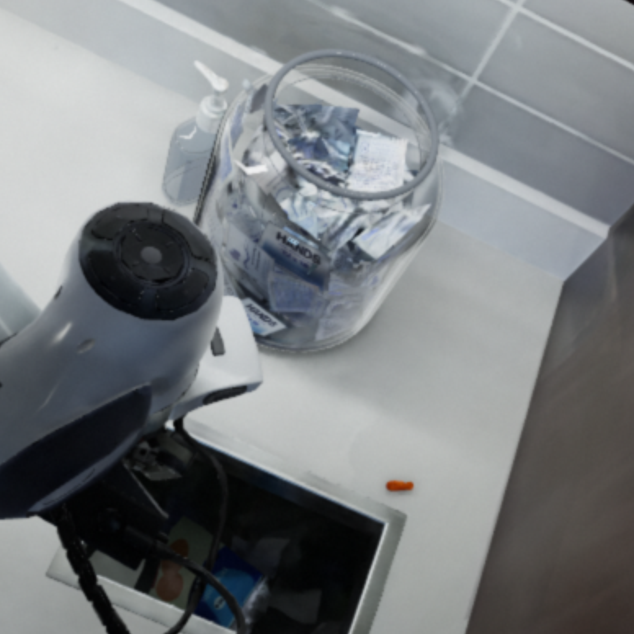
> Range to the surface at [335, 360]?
About 1.044 metres.
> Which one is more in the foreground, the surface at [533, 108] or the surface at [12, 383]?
The surface at [12, 383].
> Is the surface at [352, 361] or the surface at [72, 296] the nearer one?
The surface at [72, 296].
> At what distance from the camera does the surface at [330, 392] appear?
About 1.025 metres.
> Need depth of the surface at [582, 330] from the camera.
About 1.023 metres.
